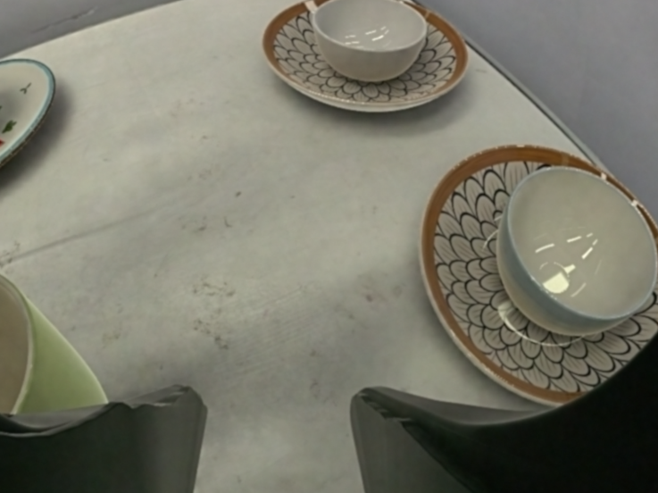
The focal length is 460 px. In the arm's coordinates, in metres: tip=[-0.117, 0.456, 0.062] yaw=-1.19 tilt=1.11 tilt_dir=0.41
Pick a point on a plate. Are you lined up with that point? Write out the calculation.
Plate: pixel (11, 155)
Spot straight below the gripper: (292, 452)
Offset right in the picture ≈ -0.243 m
Offset up in the picture ≈ 0.223 m
Picture right, in the arm's axes = (cos(yaw), sin(yaw)) = (cos(-1.19), sin(-1.19)) = (0.372, -0.928)
Picture up, in the arm's axes = (-sin(yaw), cos(yaw)) = (0.928, 0.372)
Move = offset right · picture right + offset up · picture up = -0.243 · (0.372, -0.928) + 0.223 · (0.928, 0.372) = (0.117, 0.308) m
New position = tip + move = (-0.117, 0.456) + (0.117, 0.308) = (0.000, 0.764) m
Distance to move = √(0.117² + 0.308²) = 0.329 m
Lined up (within 0.02 m)? 0.329 ≥ 0.02, so no
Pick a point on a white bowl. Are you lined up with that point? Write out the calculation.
White bowl: pixel (558, 261)
Spot straight below the gripper: (292, 452)
Offset right in the picture ≈ 0.195 m
Offset up in the picture ≈ 0.107 m
Picture right, in the arm's axes = (cos(yaw), sin(yaw)) = (cos(-1.19), sin(-1.19)) = (0.372, -0.928)
Picture up, in the arm's axes = (-sin(yaw), cos(yaw)) = (0.928, 0.372)
Move = offset right · picture right + offset up · picture up = 0.195 · (0.372, -0.928) + 0.107 · (0.928, 0.372) = (0.172, -0.141) m
New position = tip + move = (-0.117, 0.456) + (0.172, -0.141) = (0.055, 0.315) m
Distance to move = √(0.172² + (-0.141)²) = 0.222 m
Lined up (within 0.02 m)? 0.222 ≥ 0.02, so no
